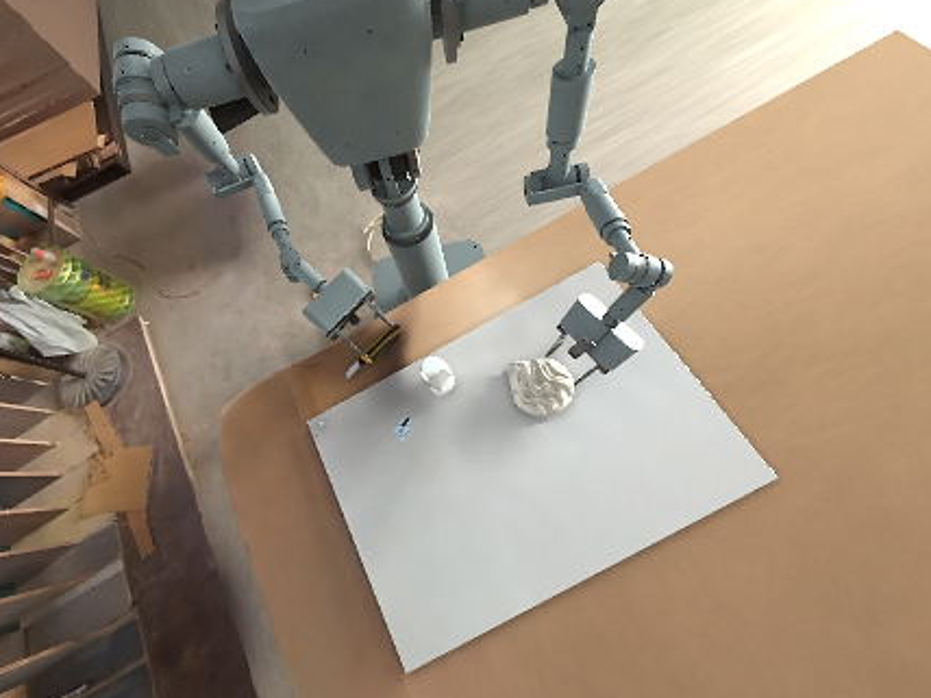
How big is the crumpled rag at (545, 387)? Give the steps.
Physical span: about 14.4 cm
Opposite edges: (511, 387), (573, 387)
Span in the image = 573 - 511 = 62 px
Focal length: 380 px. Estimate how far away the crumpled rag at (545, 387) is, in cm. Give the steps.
Depth = focal length * physical span / span in the image = 380 * 14.4 / 62 = 88.3 cm
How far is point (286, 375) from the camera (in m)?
1.126
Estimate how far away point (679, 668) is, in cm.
76.3
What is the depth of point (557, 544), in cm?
85.1
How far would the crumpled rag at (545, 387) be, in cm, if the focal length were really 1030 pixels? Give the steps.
Depth = focal length * physical span / span in the image = 1030 * 14.4 / 62 = 239.2 cm
